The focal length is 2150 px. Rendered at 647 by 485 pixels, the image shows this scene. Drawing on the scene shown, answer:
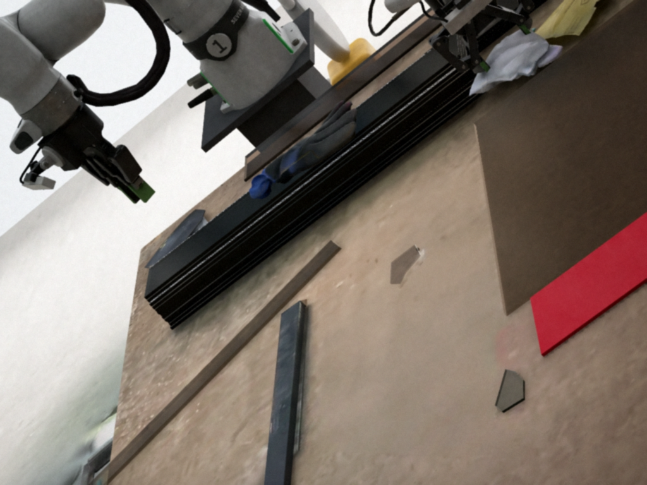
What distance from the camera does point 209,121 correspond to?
3638mm

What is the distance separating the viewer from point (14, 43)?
313.0cm

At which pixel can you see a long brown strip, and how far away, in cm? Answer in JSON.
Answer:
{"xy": [287, 140], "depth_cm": 332.8}

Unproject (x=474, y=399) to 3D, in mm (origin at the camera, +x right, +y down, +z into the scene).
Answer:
(163, 169, 2312)

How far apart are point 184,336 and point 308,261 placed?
9.42 inches

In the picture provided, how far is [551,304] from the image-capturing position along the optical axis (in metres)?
2.34

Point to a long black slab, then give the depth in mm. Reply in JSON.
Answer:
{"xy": [177, 258], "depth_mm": 3112}

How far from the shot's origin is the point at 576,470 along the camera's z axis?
2.07m

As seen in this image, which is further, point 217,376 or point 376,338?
point 217,376

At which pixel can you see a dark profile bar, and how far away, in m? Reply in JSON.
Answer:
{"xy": [287, 399], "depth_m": 2.618}

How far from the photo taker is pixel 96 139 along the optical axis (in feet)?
10.48

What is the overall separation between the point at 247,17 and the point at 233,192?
33.6 centimetres

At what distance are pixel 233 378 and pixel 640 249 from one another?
0.72 meters

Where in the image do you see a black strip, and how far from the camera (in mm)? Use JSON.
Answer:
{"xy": [185, 283], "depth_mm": 3068}

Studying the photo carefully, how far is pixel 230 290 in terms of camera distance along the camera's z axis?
3.06 meters

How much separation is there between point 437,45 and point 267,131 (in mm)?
818

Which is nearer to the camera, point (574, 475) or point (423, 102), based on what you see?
point (574, 475)

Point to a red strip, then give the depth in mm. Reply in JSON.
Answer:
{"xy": [553, 318], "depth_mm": 2309}

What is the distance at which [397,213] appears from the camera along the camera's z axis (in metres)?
2.83

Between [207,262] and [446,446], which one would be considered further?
[207,262]

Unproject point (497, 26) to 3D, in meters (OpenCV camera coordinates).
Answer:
(0.244, -0.304, 3.016)

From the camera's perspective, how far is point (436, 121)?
9.645 ft
